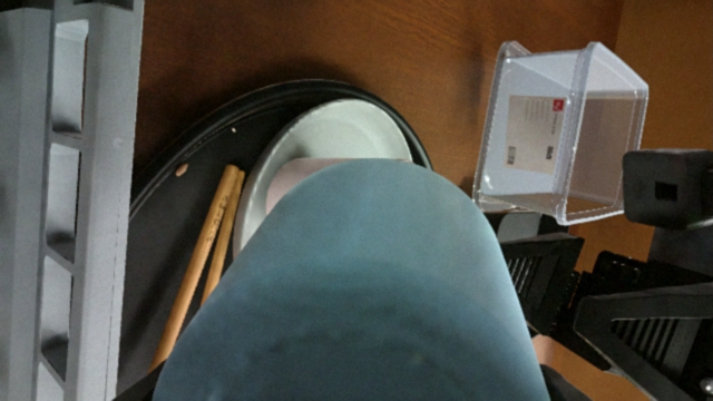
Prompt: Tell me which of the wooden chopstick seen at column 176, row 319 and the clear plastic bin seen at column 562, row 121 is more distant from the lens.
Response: the clear plastic bin

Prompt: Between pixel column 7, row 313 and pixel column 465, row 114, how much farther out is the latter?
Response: around 341 millimetres

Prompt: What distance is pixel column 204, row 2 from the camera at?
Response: around 271 millimetres

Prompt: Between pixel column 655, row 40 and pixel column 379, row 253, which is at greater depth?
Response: pixel column 655, row 40

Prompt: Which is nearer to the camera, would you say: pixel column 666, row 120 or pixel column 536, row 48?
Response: pixel column 536, row 48

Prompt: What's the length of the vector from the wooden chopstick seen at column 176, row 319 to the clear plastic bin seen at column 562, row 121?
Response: around 402 millimetres

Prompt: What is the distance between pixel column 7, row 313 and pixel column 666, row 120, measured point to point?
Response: around 979 millimetres

